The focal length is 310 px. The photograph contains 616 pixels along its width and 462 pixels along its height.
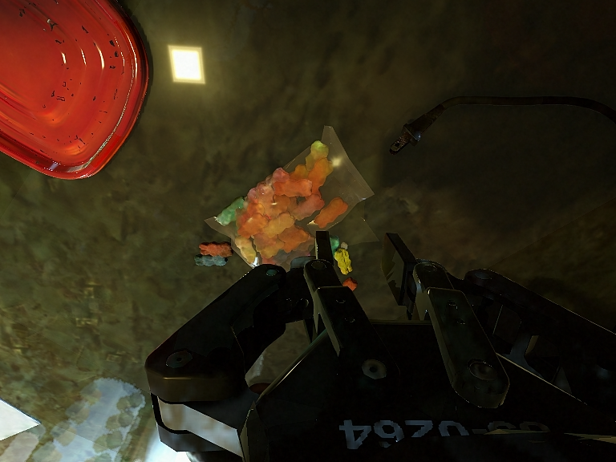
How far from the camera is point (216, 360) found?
0.082m

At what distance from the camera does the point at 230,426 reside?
71 millimetres

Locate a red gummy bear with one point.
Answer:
[210, 249]

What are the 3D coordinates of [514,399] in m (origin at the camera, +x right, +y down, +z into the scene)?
(0.047, 0.039, 0.072)

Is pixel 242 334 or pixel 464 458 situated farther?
pixel 242 334

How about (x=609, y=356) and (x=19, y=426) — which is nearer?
(x=609, y=356)

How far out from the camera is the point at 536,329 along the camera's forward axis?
10.2cm

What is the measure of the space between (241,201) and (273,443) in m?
0.216

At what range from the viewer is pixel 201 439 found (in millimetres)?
81

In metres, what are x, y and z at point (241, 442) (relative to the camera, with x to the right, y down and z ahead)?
(-0.014, 0.044, 0.066)

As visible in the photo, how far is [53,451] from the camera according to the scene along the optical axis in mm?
538

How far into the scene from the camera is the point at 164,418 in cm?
7.9

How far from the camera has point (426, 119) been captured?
22.3 centimetres

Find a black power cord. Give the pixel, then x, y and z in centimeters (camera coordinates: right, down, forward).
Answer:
(412, 132), at (7.4, -7.0, 22.3)

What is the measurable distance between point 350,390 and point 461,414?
0.079ft

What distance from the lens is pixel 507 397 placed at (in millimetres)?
73

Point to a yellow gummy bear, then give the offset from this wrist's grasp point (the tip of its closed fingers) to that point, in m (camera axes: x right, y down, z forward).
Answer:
(342, 254), offset (0.007, 0.013, 0.120)

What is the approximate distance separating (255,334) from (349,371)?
0.185 ft

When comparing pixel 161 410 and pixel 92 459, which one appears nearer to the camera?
pixel 161 410
